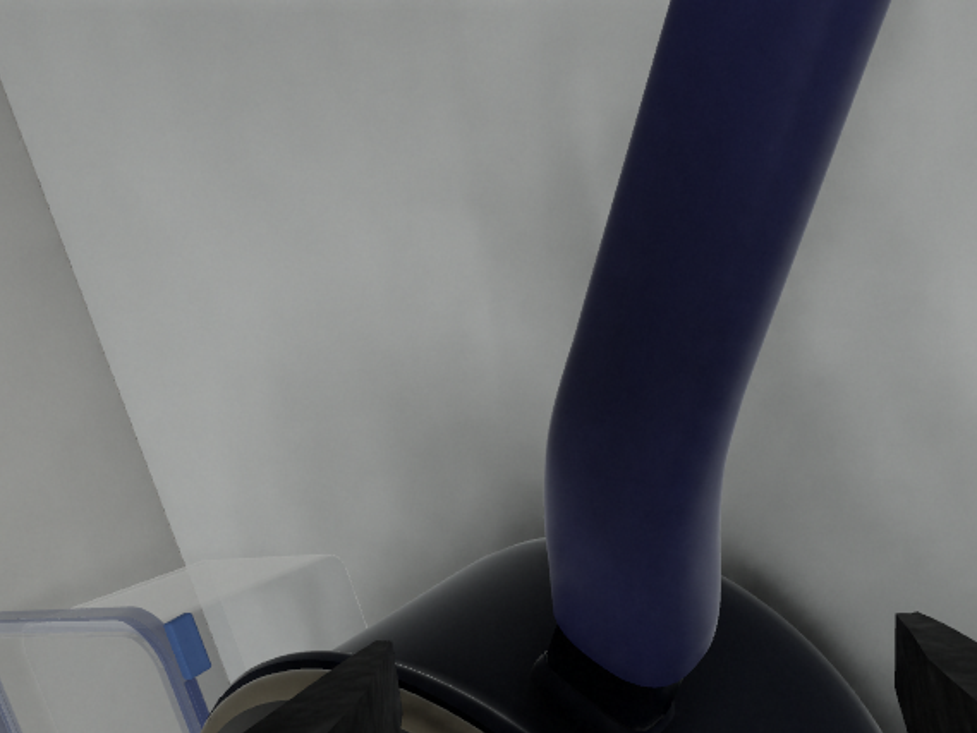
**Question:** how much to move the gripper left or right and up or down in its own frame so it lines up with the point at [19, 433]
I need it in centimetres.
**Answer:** Aligning the claw with the point at [19, 433] in the gripper's own frame takes 20.5 cm left and 5.4 cm down.

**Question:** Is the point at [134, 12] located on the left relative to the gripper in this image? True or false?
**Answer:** true

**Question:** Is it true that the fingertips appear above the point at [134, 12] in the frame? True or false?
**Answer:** False.

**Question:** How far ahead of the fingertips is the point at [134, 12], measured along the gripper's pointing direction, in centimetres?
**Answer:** Ignoring sideways offset, the point at [134, 12] is ahead of the fingertips along the gripper's axis by 21.6 cm.

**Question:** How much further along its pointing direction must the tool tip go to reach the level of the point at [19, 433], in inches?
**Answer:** Along the tool axis, the point at [19, 433] sits beyond the tool tip by 8.6 in.

